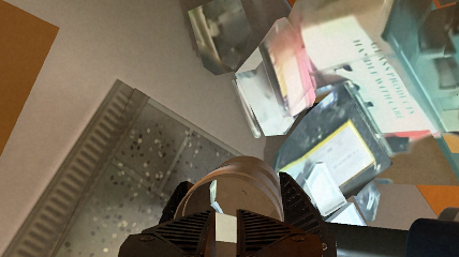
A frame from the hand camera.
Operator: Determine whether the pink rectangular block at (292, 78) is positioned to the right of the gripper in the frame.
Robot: Yes
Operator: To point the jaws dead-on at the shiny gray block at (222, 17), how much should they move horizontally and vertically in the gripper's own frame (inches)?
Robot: The in-plane displacement from the gripper axis to the shiny gray block at (222, 17) amounts to 0.3 in left and 5.8 in up.
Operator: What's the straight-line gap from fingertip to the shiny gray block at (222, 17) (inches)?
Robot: About 9.0 in from the shiny gray block at (222, 17).
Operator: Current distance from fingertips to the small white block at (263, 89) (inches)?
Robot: The fingertips are 9.0 in from the small white block at (263, 89).
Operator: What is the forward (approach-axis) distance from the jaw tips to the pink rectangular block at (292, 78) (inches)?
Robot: I'd say 8.7 in.
